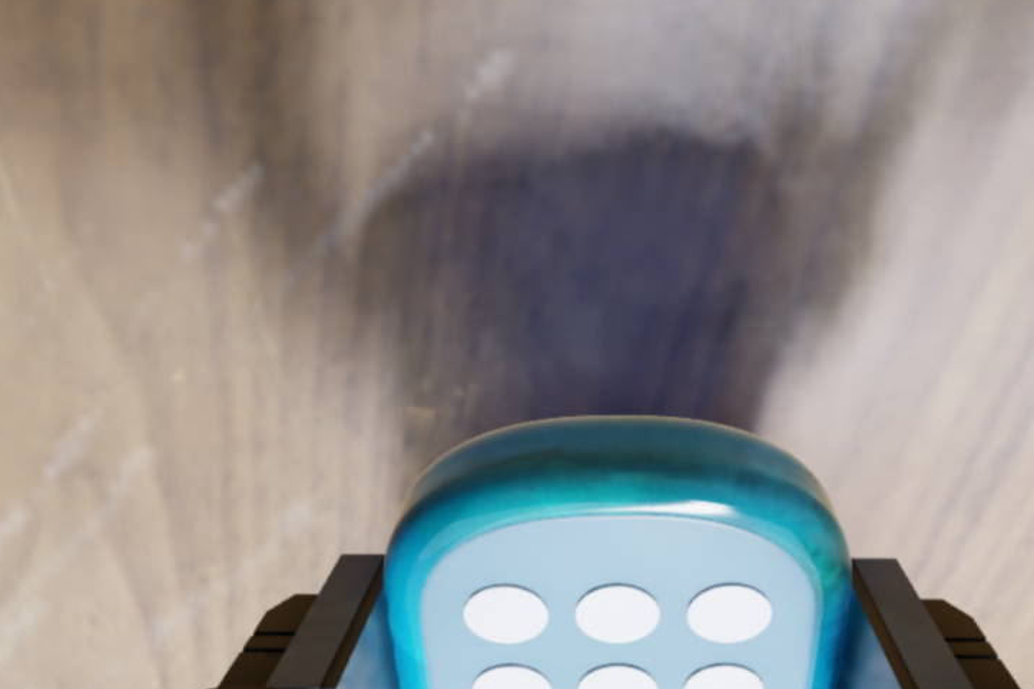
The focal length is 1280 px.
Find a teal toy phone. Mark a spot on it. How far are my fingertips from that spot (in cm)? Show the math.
Where the fingertips would meet: pixel (617, 644), depth ≈ 15.1 cm
Teal toy phone: pixel (530, 653), depth ≈ 14.2 cm
Forward = object depth - fingertip depth = 14.2 - 15.1 = -0.9 cm
Right of the fingertips ≈ -1.0 cm
Down from the fingertips ≈ -0.1 cm
Distance = √(forward² + right² + down²) = √((-0.9)² + (-1.0)² + (-0.1)²) = 1.3 cm
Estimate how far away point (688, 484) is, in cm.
12.8
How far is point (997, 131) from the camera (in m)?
0.15
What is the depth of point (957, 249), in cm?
16.3
